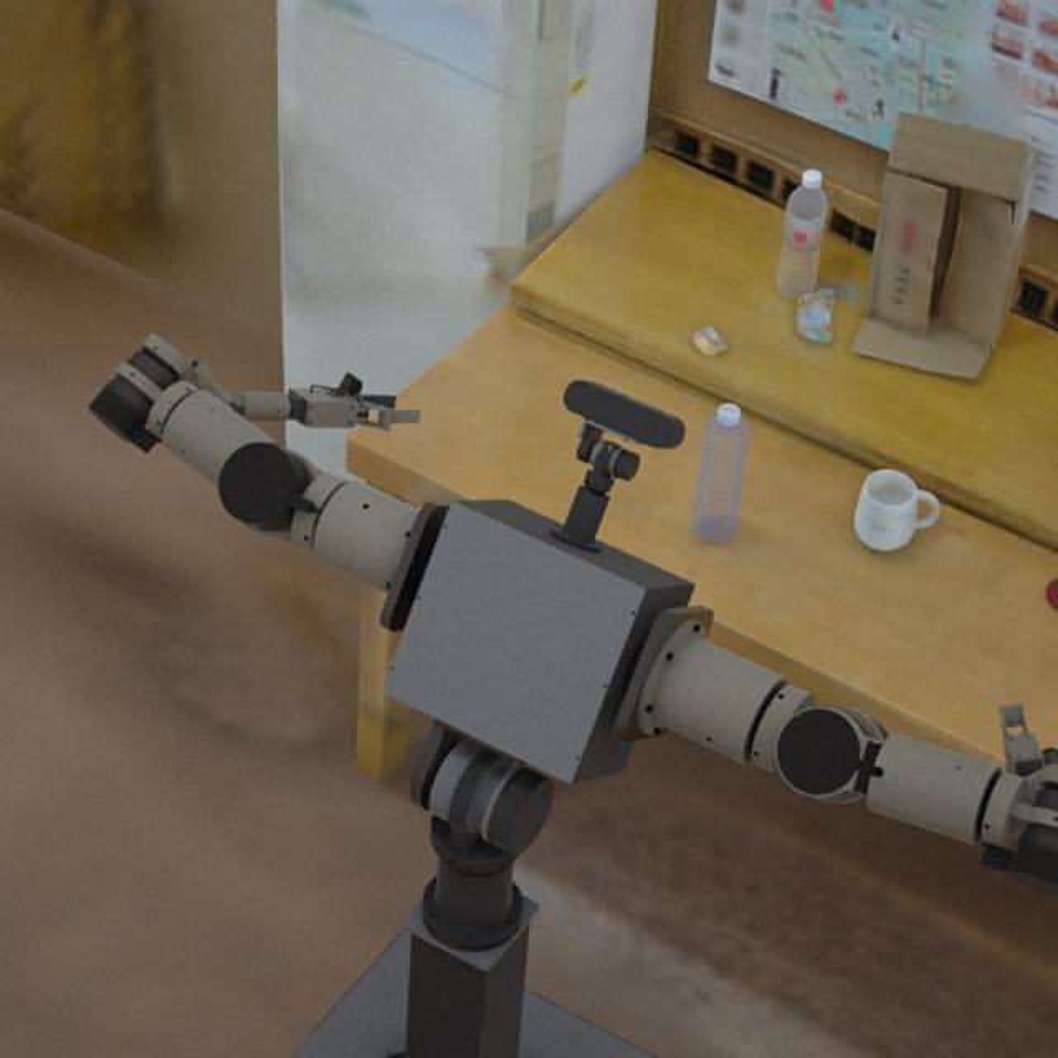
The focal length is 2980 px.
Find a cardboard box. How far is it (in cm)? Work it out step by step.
Location: (939, 308)
Opposite edges: (923, 370), (970, 125)
Span in the image = √((970 - 923)² + (370 - 125)²) = 249 px
True span ≈ 41.6 cm
Distance from the camera = focal length × true span / span in the image = 2980 × 41.6 / 249 = 497.9 cm
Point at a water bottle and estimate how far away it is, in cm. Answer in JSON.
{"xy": [797, 283], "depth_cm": 491.1}
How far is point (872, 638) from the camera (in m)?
4.41
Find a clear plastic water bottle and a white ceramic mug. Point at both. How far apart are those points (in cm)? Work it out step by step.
Clear plastic water bottle: at (718, 483), depth ≈ 447.0 cm
White ceramic mug: at (895, 506), depth ≈ 447.4 cm
Offset across the image ≈ 26.8 cm
Depth offset = 447.4 - 447.0 = 0.4 cm
Total distance = √(offset across the image² + depth offset²) = √(26.8² + 0.4²) = 26.8 cm
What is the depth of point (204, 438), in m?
4.03
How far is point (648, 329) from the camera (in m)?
4.85
